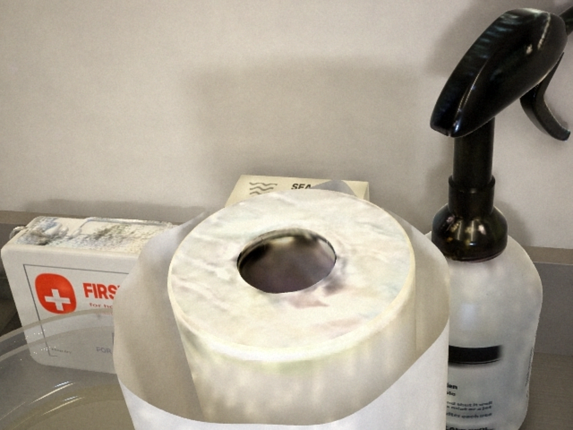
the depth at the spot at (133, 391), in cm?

30.0 centimeters

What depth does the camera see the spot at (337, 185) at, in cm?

35.5 centimeters

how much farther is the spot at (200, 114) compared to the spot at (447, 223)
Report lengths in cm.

10.4 centimeters

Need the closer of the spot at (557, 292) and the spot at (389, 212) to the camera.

the spot at (389, 212)

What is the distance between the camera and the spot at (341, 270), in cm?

29.9 centimeters

